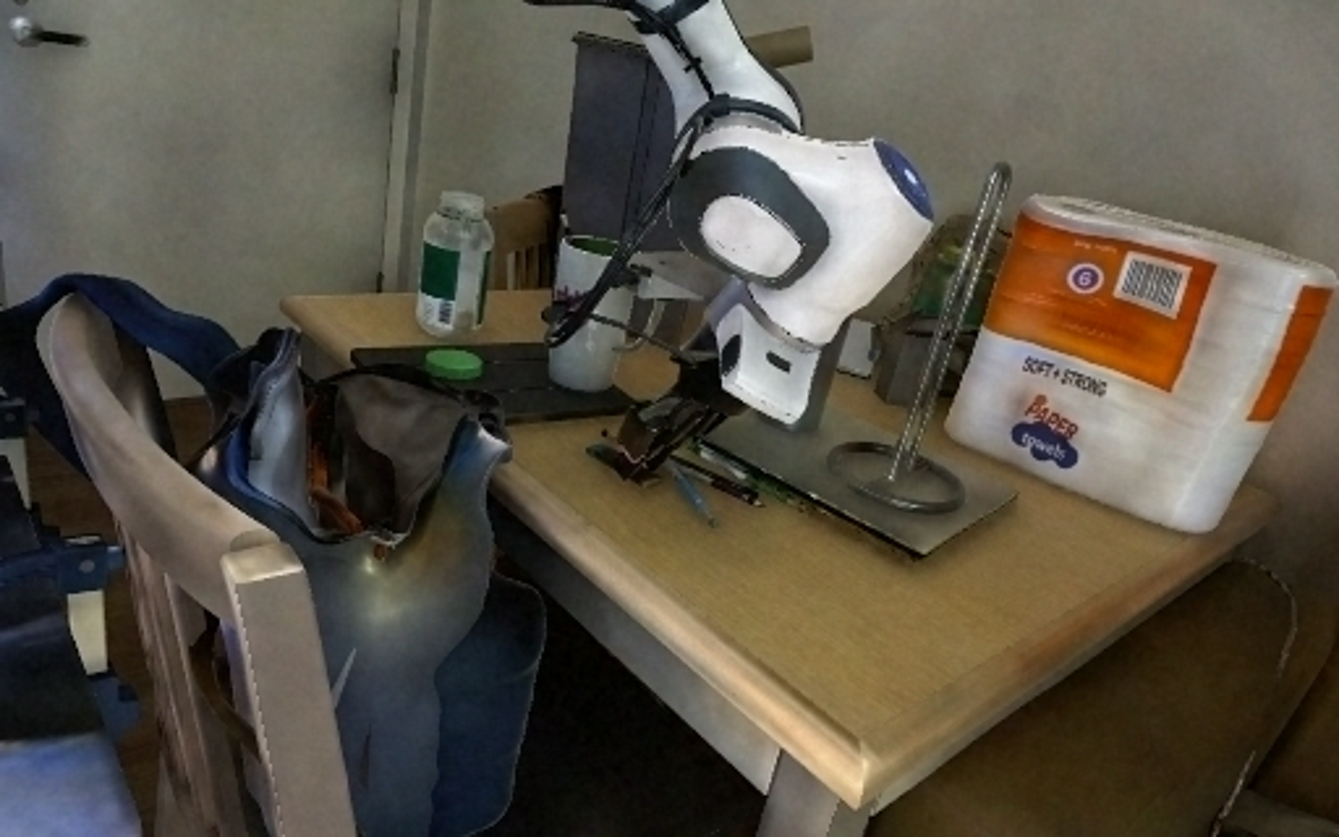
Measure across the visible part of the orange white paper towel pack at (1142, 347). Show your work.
Actual span ≈ 30.9 cm
Edge pixels: (1090, 499), (1185, 225)
Span in pixels = √((1185 - 1090)² + (499 - 225)²) = 290 px
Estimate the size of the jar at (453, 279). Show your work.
Actual span ≈ 17.2 cm
Edge pixels: (447, 337), (463, 191)
Span in pixels = √((463 - 447)² + (337 - 191)²) = 147 px
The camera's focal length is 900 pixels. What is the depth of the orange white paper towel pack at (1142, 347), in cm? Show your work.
Distance = focal length · actual span / span in pixels = 900 · 30.9 / 290 = 95.9 cm
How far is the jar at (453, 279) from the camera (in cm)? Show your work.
Distance = focal length · actual span / span in pixels = 900 · 17.2 / 147 = 105.3 cm
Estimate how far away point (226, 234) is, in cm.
235.3
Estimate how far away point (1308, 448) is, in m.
1.10
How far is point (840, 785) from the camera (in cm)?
53.5
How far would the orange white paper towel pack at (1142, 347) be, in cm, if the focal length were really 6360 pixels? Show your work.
Distance = focal length · actual span / span in pixels = 6360 · 30.9 / 290 = 677.7 cm
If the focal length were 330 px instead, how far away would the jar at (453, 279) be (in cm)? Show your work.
Distance = focal length · actual span / span in pixels = 330 · 17.2 / 147 = 38.6 cm
